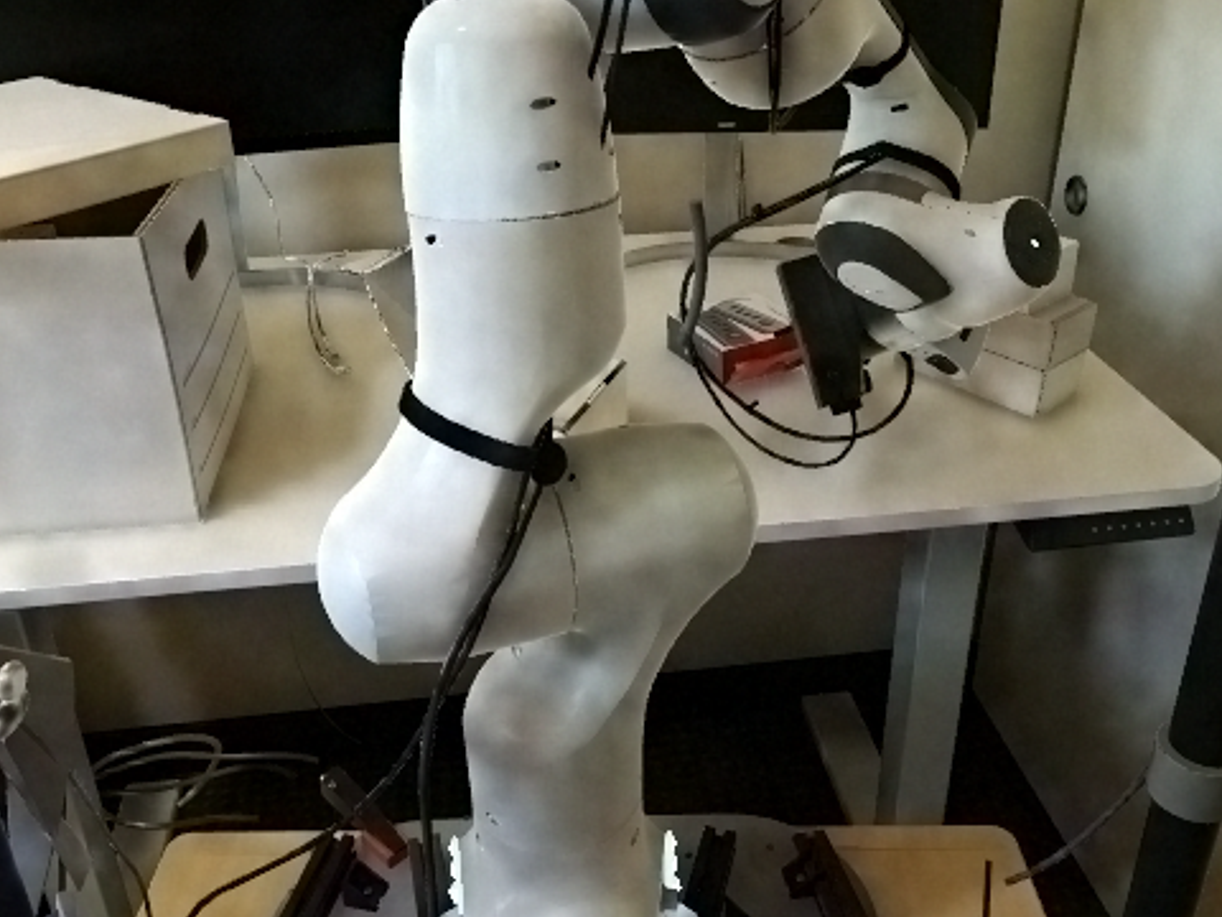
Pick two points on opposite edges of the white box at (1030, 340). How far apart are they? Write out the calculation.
True span ≈ 10.0 cm
Endpoints: (995, 351), (1094, 322)
Span in the image = √((1094 - 995)² + (351 - 322)²) = 103 px
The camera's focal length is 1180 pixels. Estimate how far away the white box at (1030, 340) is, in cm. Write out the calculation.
Distance = focal length × true span / span in the image = 1180 × 10.0 / 103 = 114.6 cm
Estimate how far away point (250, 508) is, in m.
1.045
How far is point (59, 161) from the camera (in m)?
0.952
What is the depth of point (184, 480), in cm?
100.6
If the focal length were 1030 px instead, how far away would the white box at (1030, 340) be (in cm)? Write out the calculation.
Distance = focal length × true span / span in the image = 1030 × 10.0 / 103 = 100.0 cm
